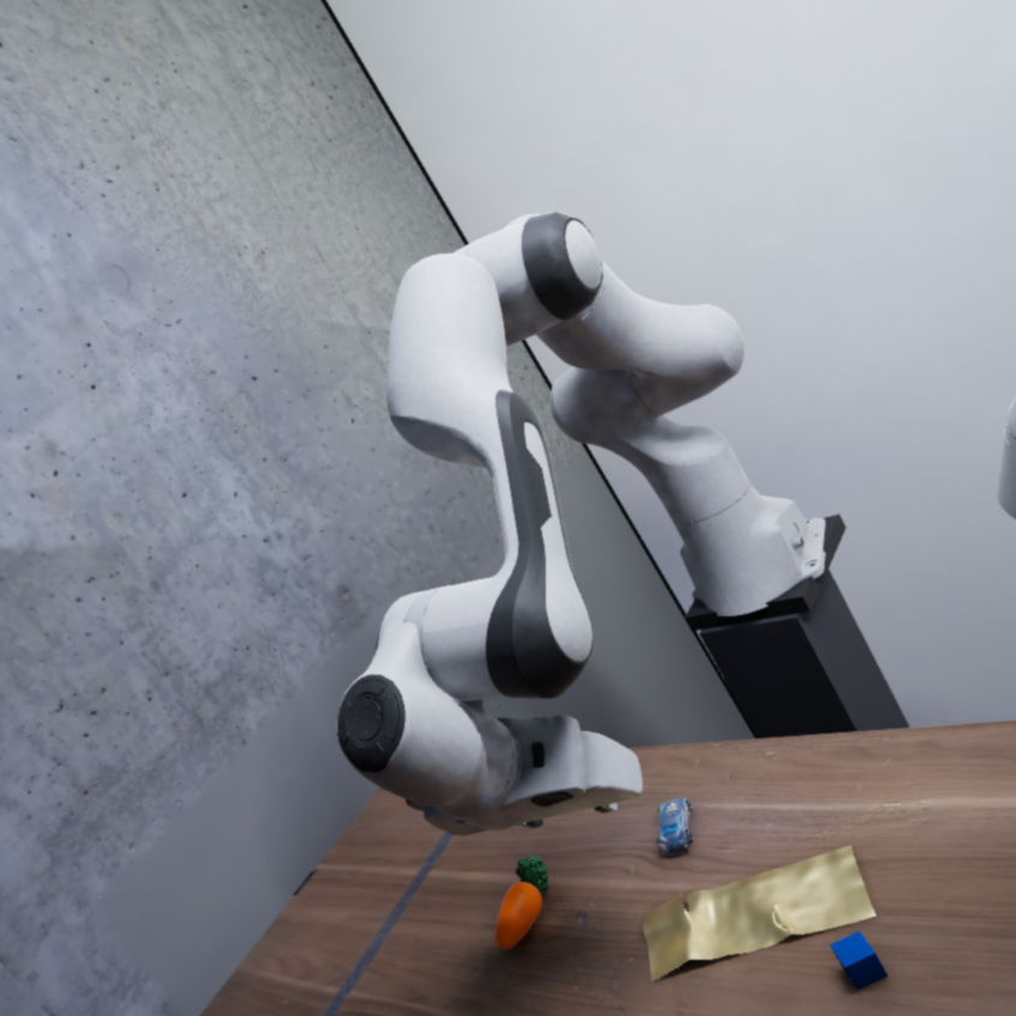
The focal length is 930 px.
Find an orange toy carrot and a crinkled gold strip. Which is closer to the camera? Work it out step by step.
Orange toy carrot: pixel (512, 917), depth ≈ 94.5 cm
Crinkled gold strip: pixel (729, 913), depth ≈ 83.2 cm
Comparison: 83.2 < 94.5
Answer: crinkled gold strip
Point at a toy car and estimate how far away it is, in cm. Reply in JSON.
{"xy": [667, 840], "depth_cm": 93.7}
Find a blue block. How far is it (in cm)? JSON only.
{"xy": [857, 947], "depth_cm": 70.5}
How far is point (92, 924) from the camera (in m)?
1.101
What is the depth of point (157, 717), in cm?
121.3
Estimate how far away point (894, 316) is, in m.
1.528
